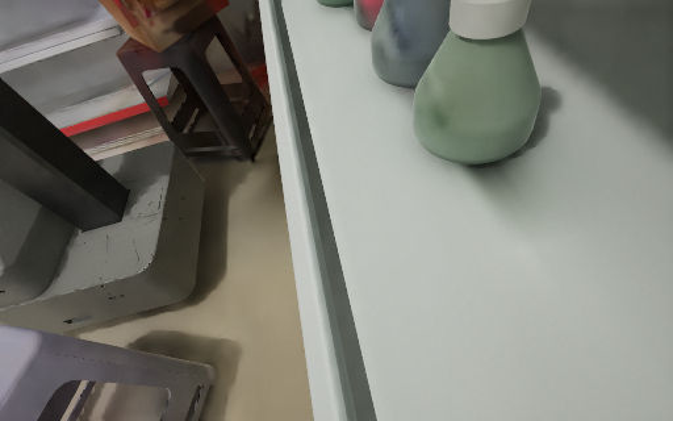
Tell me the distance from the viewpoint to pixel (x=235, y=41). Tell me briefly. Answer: Depth: 1692 mm.
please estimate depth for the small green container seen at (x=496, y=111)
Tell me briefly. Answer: Maybe 123 mm.
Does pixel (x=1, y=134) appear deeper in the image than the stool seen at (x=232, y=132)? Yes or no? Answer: No
